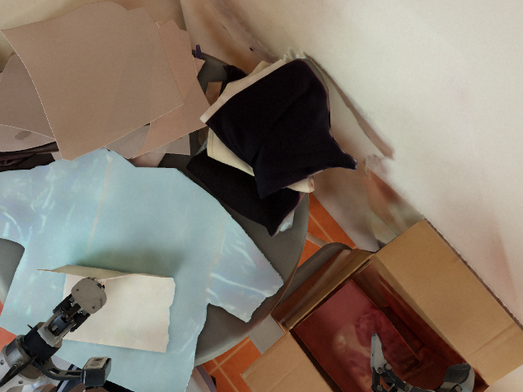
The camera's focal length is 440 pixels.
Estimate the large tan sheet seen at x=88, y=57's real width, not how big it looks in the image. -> 29.0 centimeters
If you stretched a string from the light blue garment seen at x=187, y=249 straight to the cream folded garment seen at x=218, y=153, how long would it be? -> 21.5 centimeters
